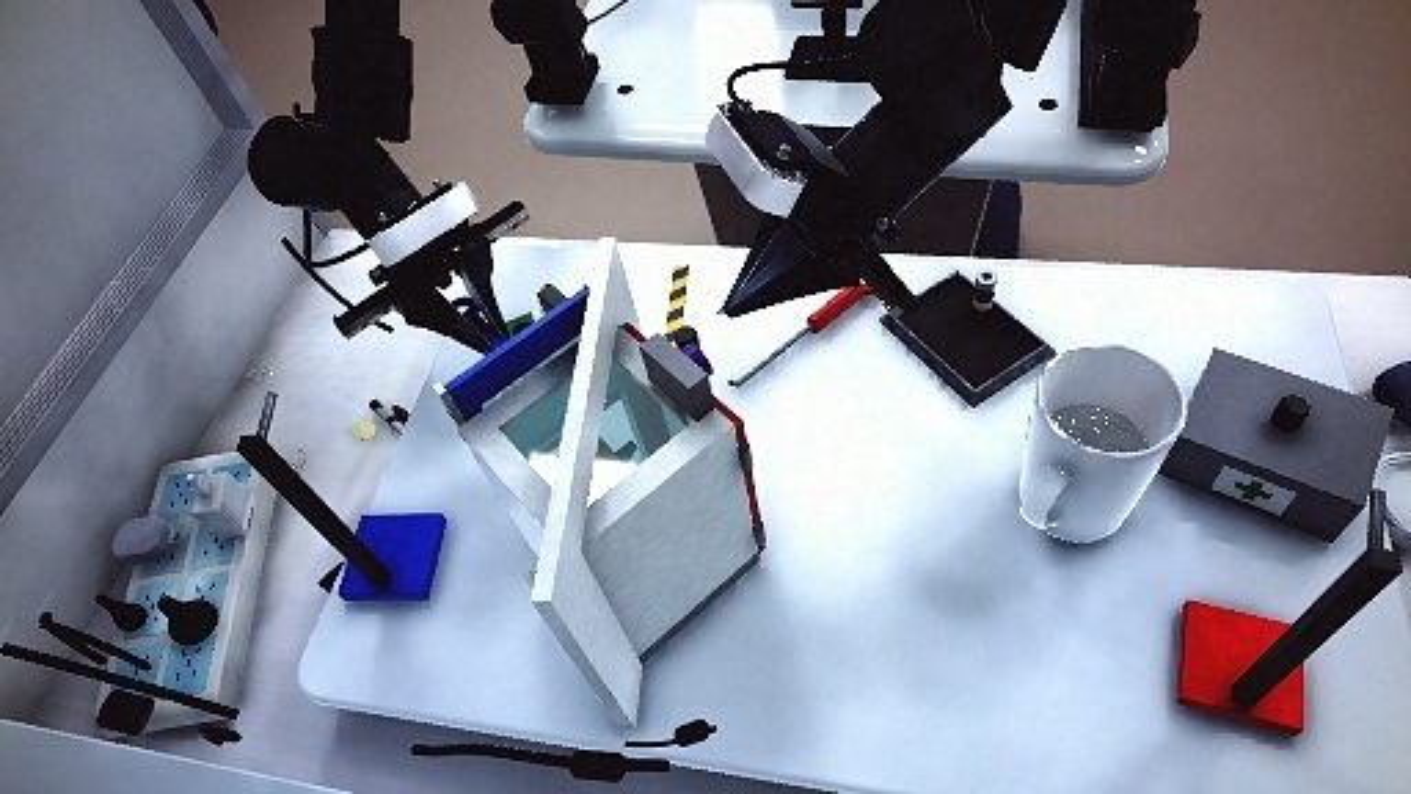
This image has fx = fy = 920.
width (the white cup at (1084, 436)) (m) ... 0.081
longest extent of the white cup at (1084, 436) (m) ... 0.126
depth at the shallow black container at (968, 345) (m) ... 0.730
